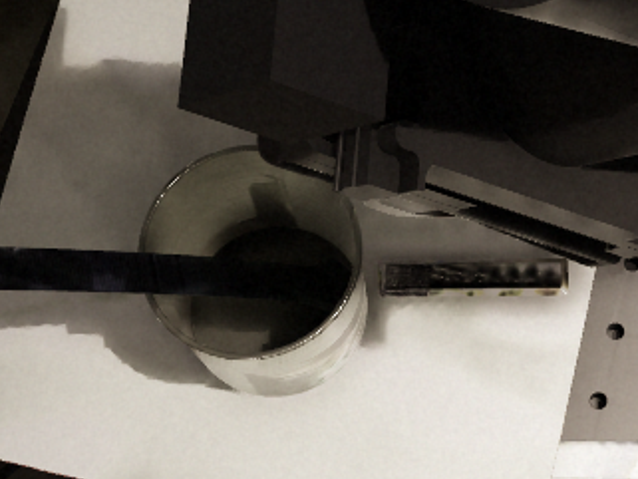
Input: Given 100cm, is point [374, 352] nearer the camera than that? (Y/N)
Output: Y
Input: Which has the larger depth value, the black strap @ [22, 277] or point [567, 293]?
Output: point [567, 293]
Input: Tell me how far into the scene point [525, 438] sits, measured from the camera. I need it in cm. Leave out the unit.
Output: 63.5
Input: nearer the camera? point [173, 368] or point [539, 207]
Output: point [539, 207]
Input: In this image, which is closer: point [472, 209] or point [277, 209]?
Output: point [472, 209]
Input: How far is point [472, 209] to the black strap @ [22, 277]? I need it in cm. Leave out the unit.
Output: 17.2
Input: How far does point [525, 438] sit from point [539, 207]? I need it in cm. Leave out the unit.
Output: 23.7
